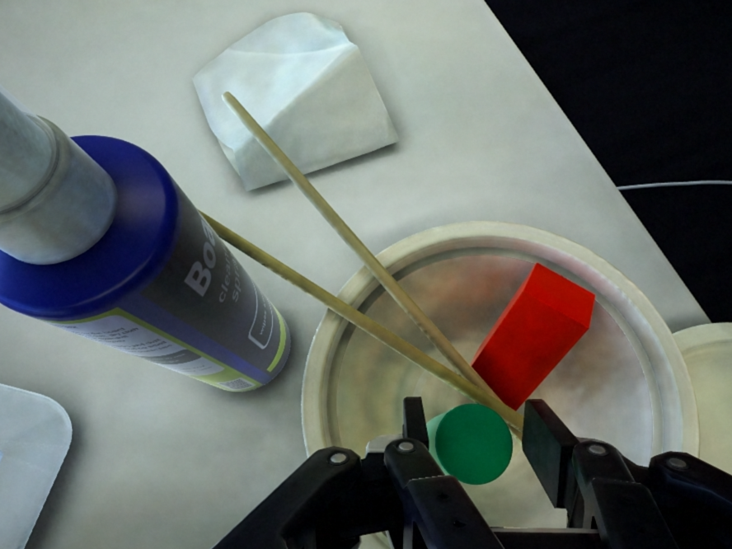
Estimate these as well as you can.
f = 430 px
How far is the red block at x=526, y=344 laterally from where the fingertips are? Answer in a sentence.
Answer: Taken left-right from the claw, the red block at x=526, y=344 is located 0.027 m to the right.
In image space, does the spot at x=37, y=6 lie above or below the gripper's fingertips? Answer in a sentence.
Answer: In the frame, the spot at x=37, y=6 is above the gripper's fingertips.
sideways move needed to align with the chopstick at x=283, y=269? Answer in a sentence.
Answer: The left-right offset of the chopstick at x=283, y=269 with respect to the end effector is 0.073 m to the left.
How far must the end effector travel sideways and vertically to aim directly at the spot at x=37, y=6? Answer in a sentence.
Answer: Lining up the fingers on the spot at x=37, y=6 means moving them 0.285 m to the left and 0.225 m up.
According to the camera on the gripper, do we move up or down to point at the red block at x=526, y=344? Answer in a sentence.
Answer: Pointing the TCP at the red block at x=526, y=344 means moving it in the image up.
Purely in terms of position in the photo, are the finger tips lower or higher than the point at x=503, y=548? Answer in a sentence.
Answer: In the photo, the finger tips appear higher than the point at x=503, y=548.
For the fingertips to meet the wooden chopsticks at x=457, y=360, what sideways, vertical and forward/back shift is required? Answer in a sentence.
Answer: The arm brings its fingertips to the wooden chopsticks at x=457, y=360 by translating the gripper 0.002 m to the left, 0.014 m up and 0.027 m forward.
